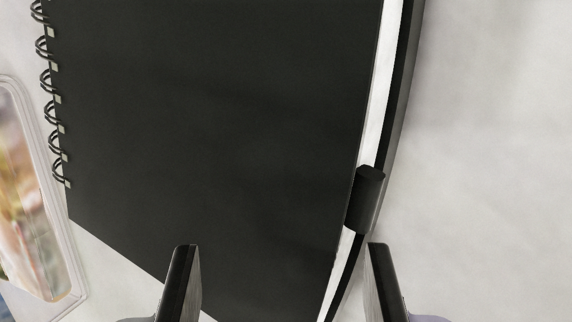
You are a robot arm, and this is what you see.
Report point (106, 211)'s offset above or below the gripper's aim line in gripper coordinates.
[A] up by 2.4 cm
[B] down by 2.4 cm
[B]
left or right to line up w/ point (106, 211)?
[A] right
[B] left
[B]
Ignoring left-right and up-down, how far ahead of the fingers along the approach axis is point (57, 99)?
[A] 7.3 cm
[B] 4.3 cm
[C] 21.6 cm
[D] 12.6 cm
[A]
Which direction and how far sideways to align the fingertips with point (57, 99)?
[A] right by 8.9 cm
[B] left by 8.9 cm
[B]
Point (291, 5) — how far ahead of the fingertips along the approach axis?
0.9 cm
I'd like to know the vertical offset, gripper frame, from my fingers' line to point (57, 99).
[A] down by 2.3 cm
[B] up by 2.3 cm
[B]
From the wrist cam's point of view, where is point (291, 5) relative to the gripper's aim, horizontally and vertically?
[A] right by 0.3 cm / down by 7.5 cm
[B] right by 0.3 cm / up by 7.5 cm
[B]
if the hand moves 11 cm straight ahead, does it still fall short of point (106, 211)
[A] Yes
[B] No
[B]
